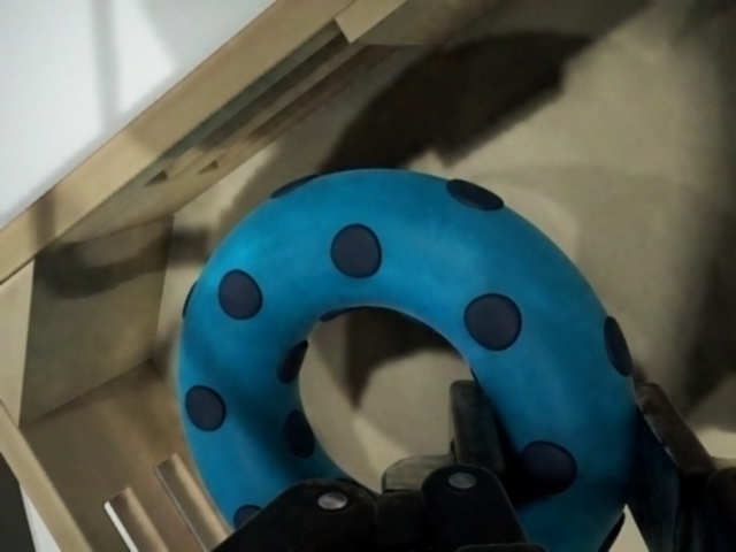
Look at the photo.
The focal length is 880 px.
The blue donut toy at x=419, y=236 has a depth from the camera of 0.15 meters.
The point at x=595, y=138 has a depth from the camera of 0.18 meters.
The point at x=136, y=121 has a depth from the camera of 0.17 meters.
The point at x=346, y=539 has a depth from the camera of 0.11 meters.
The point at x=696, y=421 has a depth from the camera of 0.19 meters.
